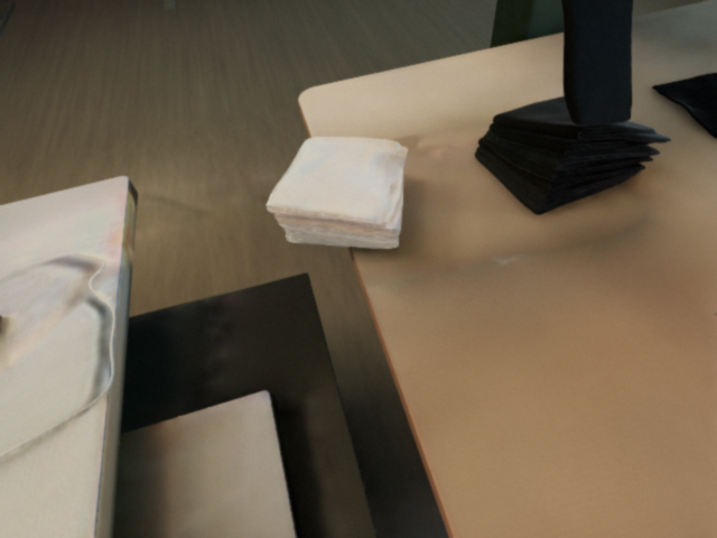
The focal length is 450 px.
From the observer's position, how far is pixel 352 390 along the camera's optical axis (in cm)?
129.0

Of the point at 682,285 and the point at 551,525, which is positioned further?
the point at 682,285

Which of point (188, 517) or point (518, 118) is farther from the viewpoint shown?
point (518, 118)

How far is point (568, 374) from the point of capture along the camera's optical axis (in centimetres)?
50.2

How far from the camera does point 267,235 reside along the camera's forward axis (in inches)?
66.49

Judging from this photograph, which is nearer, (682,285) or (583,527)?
(583,527)

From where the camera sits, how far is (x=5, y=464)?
1.546 ft

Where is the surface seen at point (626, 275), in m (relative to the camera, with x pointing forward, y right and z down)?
(0.577, 0.341, 0.008)

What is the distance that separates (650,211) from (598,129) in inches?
6.74

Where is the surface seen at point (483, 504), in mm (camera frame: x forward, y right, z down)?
(430, 118, 223)

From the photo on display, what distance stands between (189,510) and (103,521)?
0.458ft

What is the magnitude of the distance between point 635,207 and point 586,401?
31.9 cm

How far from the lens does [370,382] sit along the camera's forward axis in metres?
1.301

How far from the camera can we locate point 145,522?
1.840 ft

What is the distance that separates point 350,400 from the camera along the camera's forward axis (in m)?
1.273

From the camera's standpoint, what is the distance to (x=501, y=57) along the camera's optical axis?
926mm

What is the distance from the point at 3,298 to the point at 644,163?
3.098 feet
